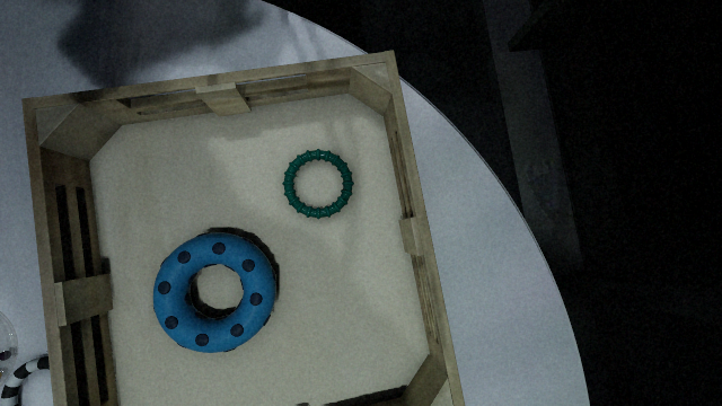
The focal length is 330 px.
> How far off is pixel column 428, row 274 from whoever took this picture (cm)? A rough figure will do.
about 26 centimeters
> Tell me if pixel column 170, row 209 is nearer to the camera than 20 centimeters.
no
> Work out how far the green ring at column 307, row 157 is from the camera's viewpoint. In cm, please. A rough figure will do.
about 30 centimeters
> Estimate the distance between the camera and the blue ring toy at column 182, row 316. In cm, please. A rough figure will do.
about 26 centimeters
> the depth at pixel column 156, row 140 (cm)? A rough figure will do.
about 30 centimeters
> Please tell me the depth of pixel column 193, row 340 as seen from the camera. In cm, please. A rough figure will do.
about 26 centimeters
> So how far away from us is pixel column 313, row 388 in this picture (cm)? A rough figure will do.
about 29 centimeters
